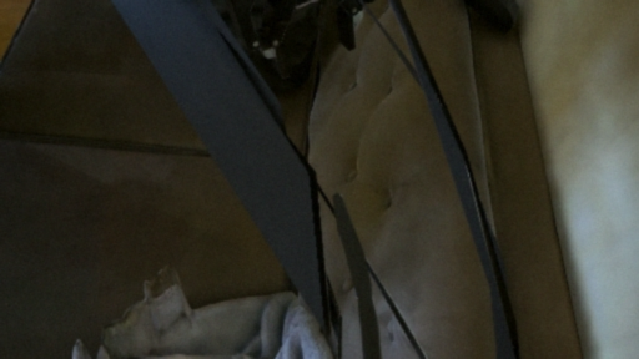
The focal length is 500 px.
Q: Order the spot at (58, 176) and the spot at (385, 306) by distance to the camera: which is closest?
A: The spot at (385, 306)
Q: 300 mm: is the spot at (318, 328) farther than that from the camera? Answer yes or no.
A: Yes
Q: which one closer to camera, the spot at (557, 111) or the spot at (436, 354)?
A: The spot at (436, 354)
